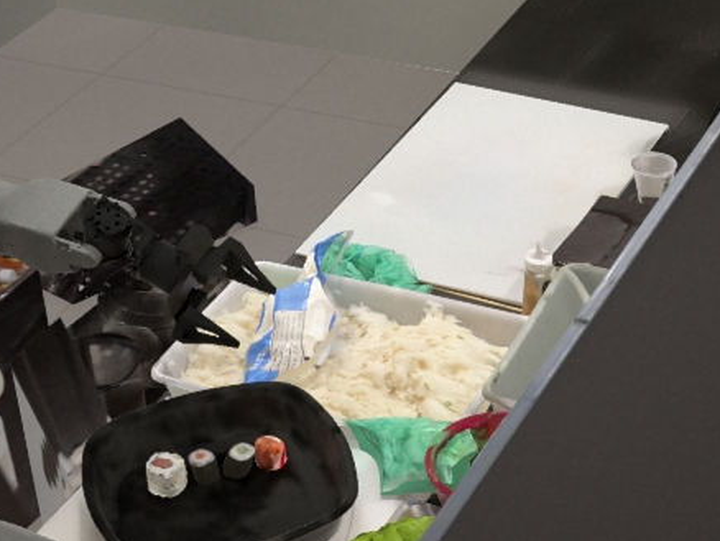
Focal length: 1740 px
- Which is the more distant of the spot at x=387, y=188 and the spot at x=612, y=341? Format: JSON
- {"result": "spot at x=387, y=188"}
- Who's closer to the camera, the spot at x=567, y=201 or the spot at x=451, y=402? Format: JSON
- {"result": "spot at x=451, y=402"}
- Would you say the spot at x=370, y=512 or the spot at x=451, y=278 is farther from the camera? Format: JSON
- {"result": "spot at x=451, y=278"}
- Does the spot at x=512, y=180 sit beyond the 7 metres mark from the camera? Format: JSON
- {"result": false}
